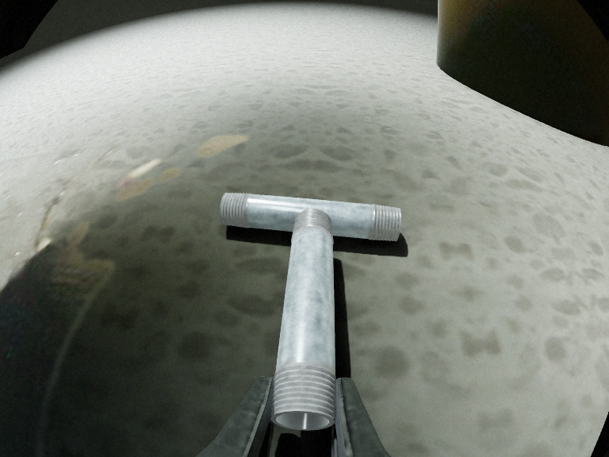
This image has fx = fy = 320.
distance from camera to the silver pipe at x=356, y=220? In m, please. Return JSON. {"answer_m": 0.16}
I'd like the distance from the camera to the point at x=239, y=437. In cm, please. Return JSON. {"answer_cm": 6}
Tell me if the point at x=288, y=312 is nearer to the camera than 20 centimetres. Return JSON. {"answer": true}
